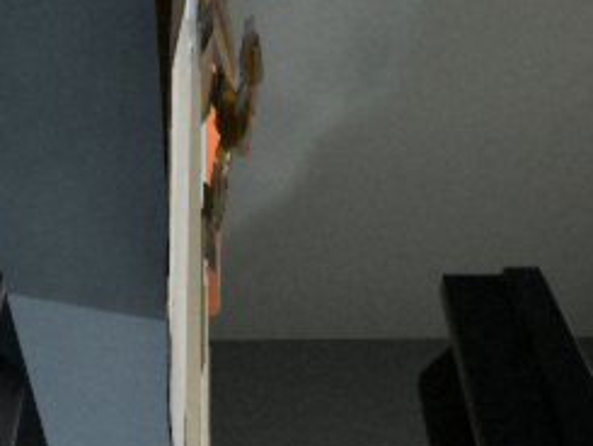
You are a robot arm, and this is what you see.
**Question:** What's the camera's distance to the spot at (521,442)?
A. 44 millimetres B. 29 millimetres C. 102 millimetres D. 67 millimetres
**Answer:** C. 102 millimetres

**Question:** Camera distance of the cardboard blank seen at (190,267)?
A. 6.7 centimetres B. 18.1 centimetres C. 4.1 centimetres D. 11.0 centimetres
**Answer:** B. 18.1 centimetres

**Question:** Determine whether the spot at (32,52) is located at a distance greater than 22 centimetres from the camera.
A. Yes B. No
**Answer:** B. No

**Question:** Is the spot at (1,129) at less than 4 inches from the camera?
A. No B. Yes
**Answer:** A. No

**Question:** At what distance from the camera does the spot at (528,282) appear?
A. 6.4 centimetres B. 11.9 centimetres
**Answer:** B. 11.9 centimetres

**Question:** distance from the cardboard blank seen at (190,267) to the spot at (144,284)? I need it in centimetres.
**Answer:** 1.3 centimetres

